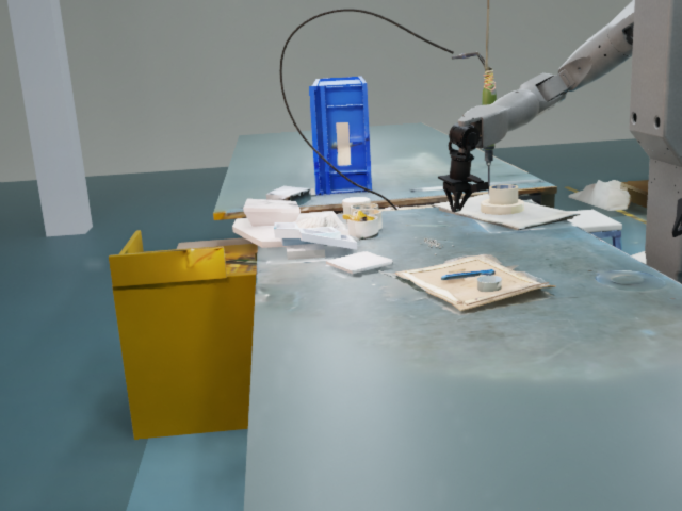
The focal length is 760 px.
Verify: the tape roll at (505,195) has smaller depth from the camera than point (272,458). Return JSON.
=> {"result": false}
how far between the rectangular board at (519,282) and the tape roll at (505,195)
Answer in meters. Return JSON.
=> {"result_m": 0.66}
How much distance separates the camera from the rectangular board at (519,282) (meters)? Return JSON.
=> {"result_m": 1.68}
